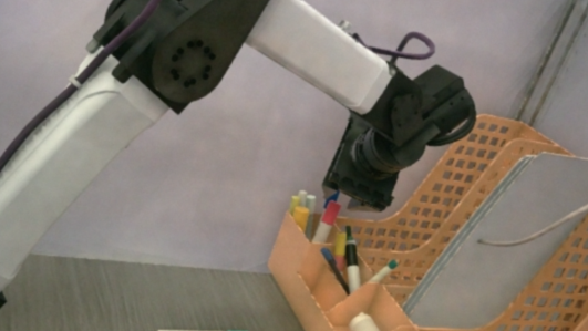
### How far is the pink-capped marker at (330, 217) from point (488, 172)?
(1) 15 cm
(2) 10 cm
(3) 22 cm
(3)

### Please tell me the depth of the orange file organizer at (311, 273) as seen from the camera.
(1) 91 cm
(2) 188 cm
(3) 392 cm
(1)

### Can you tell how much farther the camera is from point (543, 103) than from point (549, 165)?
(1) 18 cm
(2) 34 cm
(2)

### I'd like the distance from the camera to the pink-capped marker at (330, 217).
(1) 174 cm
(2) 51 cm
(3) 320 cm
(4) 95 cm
(4)

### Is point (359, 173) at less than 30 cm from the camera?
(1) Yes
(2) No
(2)

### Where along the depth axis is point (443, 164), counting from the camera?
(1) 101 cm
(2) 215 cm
(1)

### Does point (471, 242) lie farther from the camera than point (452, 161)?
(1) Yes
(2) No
(2)

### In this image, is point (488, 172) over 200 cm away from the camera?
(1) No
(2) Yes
(1)

